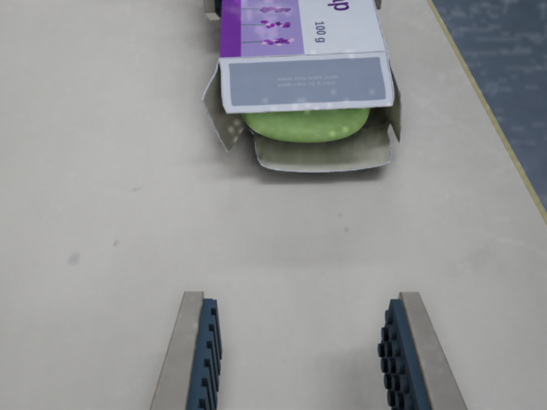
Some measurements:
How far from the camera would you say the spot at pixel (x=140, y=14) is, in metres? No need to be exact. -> 0.23 metres
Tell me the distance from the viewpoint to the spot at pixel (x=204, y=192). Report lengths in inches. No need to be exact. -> 7 inches
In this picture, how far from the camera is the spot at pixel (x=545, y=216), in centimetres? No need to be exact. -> 17 centimetres
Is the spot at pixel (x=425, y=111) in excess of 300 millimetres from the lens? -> no
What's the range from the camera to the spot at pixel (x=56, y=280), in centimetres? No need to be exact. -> 16 centimetres
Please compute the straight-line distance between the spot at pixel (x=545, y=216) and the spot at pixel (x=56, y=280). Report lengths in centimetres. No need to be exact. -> 17 centimetres
